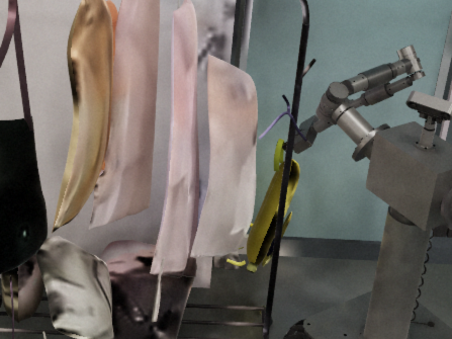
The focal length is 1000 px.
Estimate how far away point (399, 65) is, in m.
3.54
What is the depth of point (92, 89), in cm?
304.1
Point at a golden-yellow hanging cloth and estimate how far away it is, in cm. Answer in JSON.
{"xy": [84, 34], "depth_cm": 300.4}
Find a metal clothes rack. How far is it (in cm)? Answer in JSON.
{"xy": [303, 39], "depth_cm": 320.8}
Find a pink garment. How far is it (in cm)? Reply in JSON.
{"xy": [184, 242], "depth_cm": 348.3}
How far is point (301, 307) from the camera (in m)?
4.21
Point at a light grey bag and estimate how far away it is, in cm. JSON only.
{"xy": [86, 291], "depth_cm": 354.2}
